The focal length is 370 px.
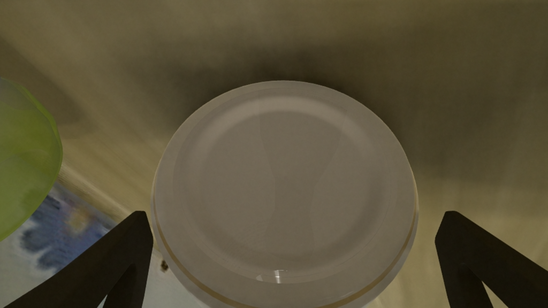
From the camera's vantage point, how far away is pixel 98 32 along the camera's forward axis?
104 millimetres

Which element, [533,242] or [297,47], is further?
[533,242]

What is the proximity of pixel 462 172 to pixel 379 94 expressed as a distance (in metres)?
0.046

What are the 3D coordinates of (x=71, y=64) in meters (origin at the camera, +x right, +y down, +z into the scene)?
(-0.065, -0.029, 0.118)

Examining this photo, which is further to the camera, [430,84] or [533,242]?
[533,242]

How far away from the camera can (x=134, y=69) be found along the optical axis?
4.49 inches

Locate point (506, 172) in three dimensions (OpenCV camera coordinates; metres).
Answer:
(0.075, 0.006, 0.120)

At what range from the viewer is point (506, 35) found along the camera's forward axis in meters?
0.080

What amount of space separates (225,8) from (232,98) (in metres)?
0.022

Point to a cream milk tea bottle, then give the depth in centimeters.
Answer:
(236, 228), 8.1 centimeters

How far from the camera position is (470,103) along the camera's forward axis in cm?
9.8

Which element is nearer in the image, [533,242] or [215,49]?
[215,49]

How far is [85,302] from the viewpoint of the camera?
77 millimetres

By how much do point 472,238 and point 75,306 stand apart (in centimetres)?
9.3

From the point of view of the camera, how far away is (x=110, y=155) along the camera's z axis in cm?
16.6

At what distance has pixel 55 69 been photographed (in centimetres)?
12.2

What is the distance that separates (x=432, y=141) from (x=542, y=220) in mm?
64

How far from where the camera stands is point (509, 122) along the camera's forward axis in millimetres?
101
